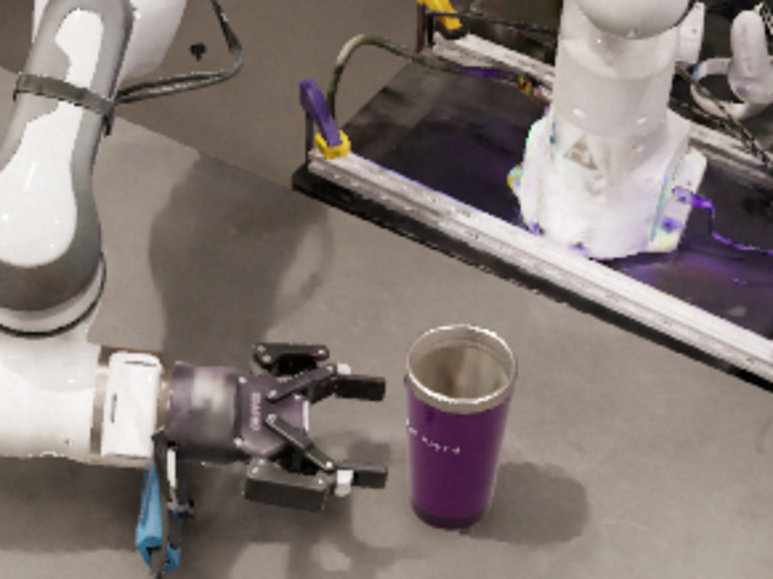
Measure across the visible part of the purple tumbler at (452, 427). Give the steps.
True size ~ 7.5 cm
Edge pixels: (406, 427), (506, 427)
Size in pixels = 506 - 406 = 100 px
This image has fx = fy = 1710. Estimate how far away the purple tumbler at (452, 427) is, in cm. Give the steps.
Distance from the camera = focal length * true size / size in pixels = 1710 * 7.5 / 100 = 128.2 cm
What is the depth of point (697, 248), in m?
1.734
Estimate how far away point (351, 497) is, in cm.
136.8
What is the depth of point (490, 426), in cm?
126.7
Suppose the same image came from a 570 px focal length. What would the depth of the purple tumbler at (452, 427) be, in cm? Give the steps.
Distance from the camera = focal length * true size / size in pixels = 570 * 7.5 / 100 = 42.8 cm
